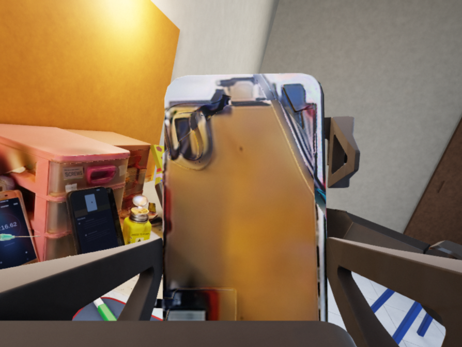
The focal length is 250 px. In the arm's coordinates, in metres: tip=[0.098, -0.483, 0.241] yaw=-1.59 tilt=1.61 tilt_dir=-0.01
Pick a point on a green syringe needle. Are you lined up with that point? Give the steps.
Green syringe needle: pixel (3, 236)
Spot straight below the gripper: below the picture
Offset right in the picture ≈ -0.169 m
Offset up in the picture ≈ 0.075 m
Picture right, in the arm's axes = (cos(yaw), sin(yaw)) = (cos(-1.59), sin(-1.59)) = (-0.019, -1.000)
Picture up, in the arm's axes = (-sin(yaw), cos(yaw)) = (1.000, -0.019)
Move = offset right × picture right + offset up × picture up = -0.169 × (-0.019, -1.000) + 0.075 × (1.000, -0.019) = (0.078, 0.168) m
Target = tip + move = (0.098, -0.483) + (0.078, 0.168) = (0.176, -0.315) m
Length of the move = √(0.078² + 0.168²) = 0.185 m
Lined up (within 0.02 m)? 0.185 ≥ 0.02, so no
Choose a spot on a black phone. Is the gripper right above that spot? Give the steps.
Black phone: pixel (89, 208)
Spot straight below the gripper: below the picture
Offset right in the picture ≈ -0.229 m
Offset up in the picture ≈ 0.315 m
Picture right, in the arm's axes = (cos(yaw), sin(yaw)) = (cos(-1.59), sin(-1.59)) = (-0.019, -1.000)
Picture up, in the arm's axes = (-sin(yaw), cos(yaw)) = (1.000, -0.019)
Move = offset right × picture right + offset up × picture up = -0.229 × (-0.019, -1.000) + 0.315 × (1.000, -0.019) = (0.319, 0.223) m
Target = tip + move = (0.098, -0.483) + (0.319, 0.223) = (0.417, -0.260) m
Length of the move = √(0.319² + 0.223²) = 0.389 m
Lined up (within 0.02 m)? 0.389 ≥ 0.02, so no
